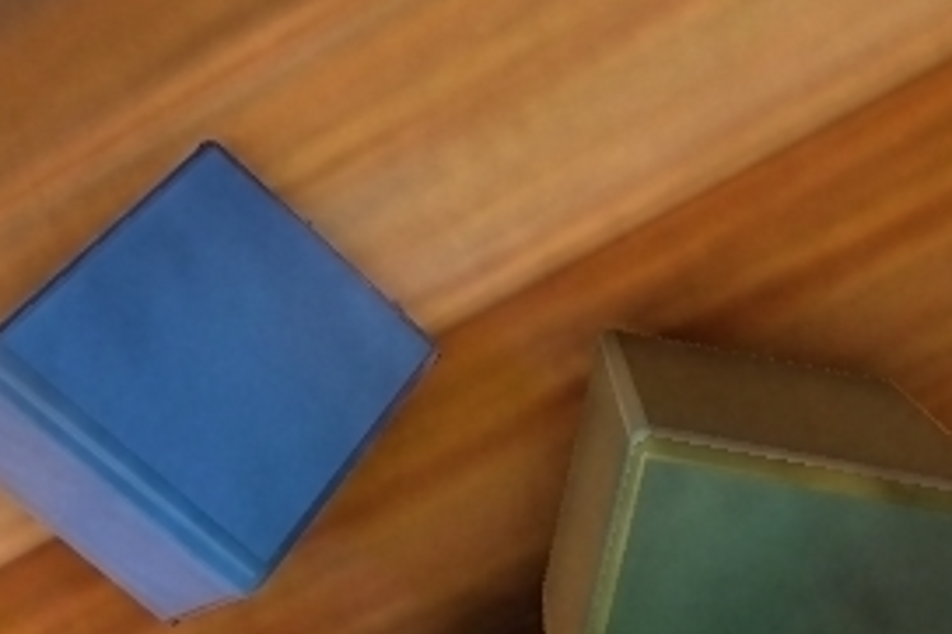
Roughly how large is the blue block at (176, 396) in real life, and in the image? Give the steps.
Real size: about 3.8 cm
Edges: (59, 537), (314, 231)
Size in pixels = sqrt((314 - 59)^2 + (537 - 231)^2) = 398 px
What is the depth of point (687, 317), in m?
0.104
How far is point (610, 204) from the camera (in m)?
0.101
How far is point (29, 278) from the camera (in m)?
0.103
